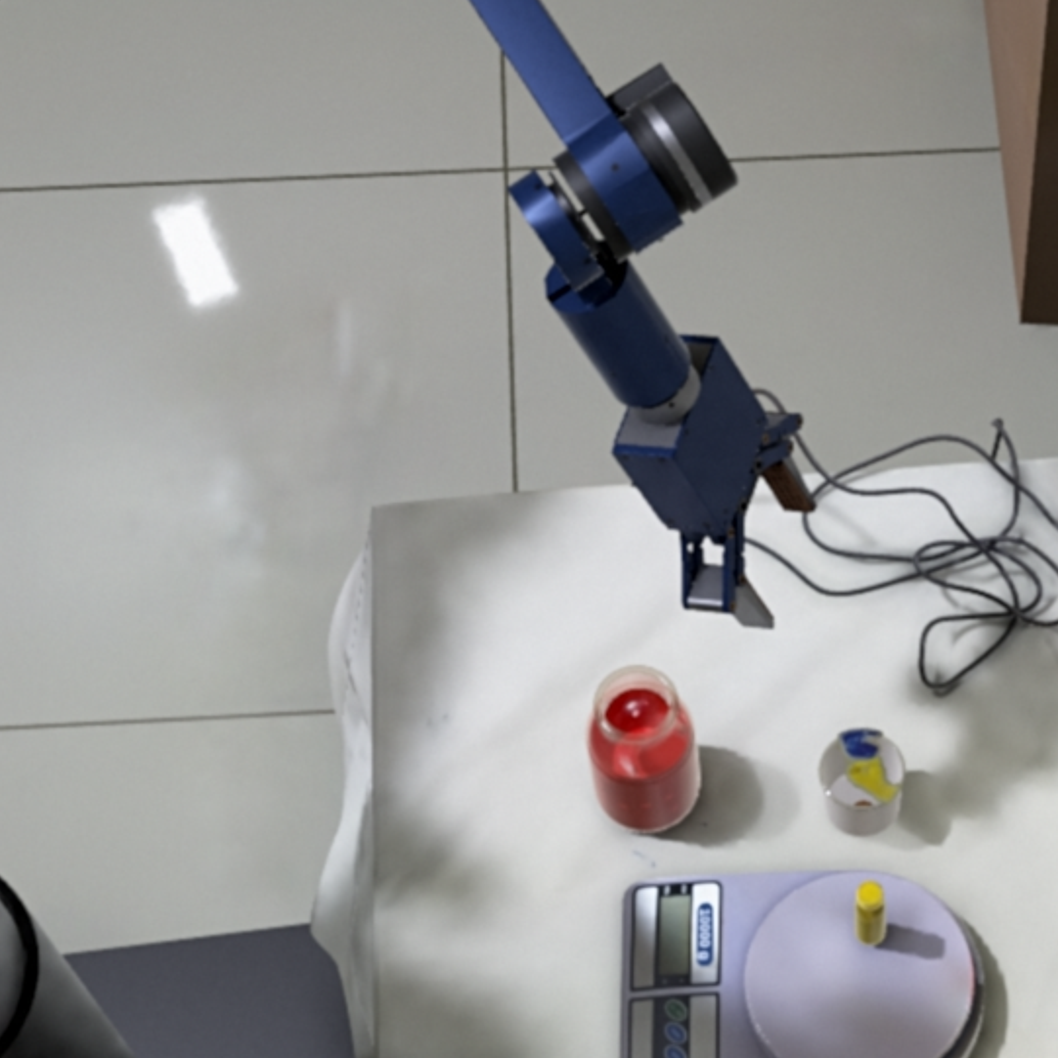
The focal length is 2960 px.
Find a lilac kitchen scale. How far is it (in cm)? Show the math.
Pixel: (785, 955)
Edge pixels: (620, 998), (983, 991)
Size in pixels = √((983 - 620)² + (998 - 991)²) = 363 px
True size ≈ 23.0 cm
Depth = focal length × true size / size in pixels = 2960 × 23.0 / 363 = 187.5 cm
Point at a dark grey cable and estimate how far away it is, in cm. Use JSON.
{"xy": [978, 542], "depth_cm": 197.8}
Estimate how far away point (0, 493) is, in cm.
288.6
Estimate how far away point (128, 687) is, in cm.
280.4
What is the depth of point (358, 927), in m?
1.95
